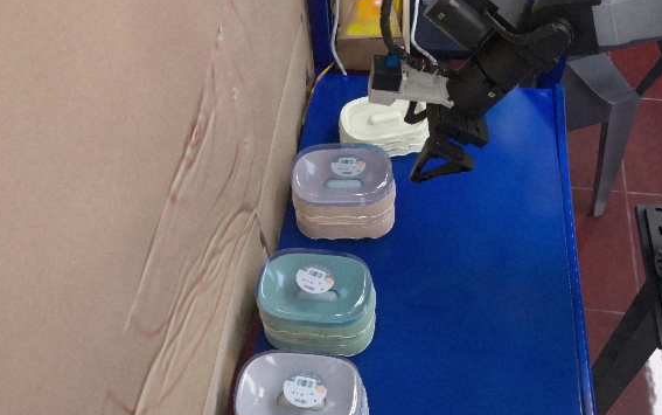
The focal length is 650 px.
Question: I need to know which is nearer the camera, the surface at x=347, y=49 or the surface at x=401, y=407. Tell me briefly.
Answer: Closer: the surface at x=401, y=407

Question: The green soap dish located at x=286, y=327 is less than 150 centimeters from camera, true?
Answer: yes

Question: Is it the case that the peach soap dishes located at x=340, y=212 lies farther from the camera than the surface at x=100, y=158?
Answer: yes

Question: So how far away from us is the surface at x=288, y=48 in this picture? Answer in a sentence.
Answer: Its depth is about 93 centimeters.

